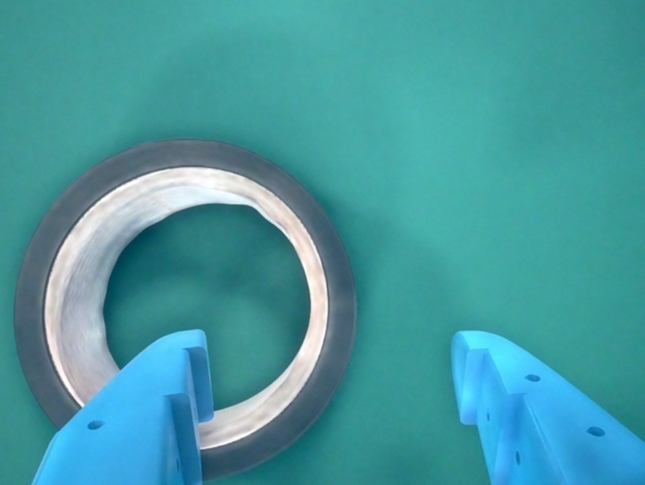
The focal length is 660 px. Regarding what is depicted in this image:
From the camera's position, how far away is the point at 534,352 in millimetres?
118

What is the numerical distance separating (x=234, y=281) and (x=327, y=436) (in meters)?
0.032

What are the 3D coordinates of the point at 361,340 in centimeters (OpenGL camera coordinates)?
(0.7, -1.8, -11.9)

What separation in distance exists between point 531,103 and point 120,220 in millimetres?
76

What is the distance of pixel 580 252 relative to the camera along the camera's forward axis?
4.69 inches

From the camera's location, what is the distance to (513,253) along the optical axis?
0.119 meters

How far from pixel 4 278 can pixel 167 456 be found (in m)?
0.074

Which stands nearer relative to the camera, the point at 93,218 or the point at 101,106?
the point at 93,218

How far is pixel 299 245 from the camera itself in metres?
0.101

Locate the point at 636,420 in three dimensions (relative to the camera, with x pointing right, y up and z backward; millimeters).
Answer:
(56, -31, -117)

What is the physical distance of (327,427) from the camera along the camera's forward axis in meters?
0.118

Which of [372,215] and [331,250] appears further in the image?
[372,215]

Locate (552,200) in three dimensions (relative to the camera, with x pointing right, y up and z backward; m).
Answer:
(0.042, 0.008, -0.120)

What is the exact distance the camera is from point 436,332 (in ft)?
0.389

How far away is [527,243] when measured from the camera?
0.119 m

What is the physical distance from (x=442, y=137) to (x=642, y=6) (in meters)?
0.044

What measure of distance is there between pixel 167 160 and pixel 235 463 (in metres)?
0.047

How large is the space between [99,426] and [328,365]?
4.0 cm

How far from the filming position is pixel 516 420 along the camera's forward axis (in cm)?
7.2

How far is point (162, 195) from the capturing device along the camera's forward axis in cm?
10.7
